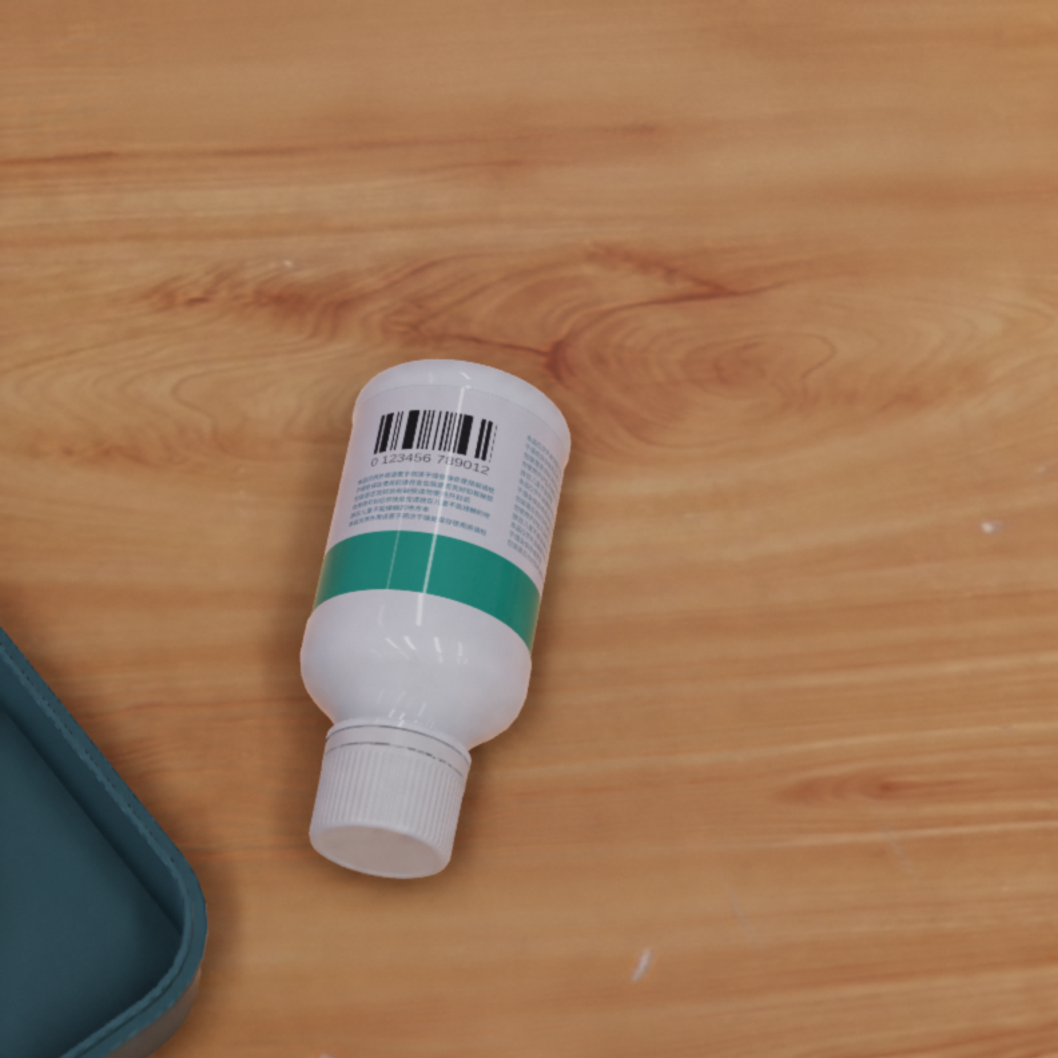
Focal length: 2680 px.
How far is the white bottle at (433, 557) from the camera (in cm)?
55.2
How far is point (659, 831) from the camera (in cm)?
54.4
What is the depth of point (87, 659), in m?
0.550
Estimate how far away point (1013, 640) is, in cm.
56.9
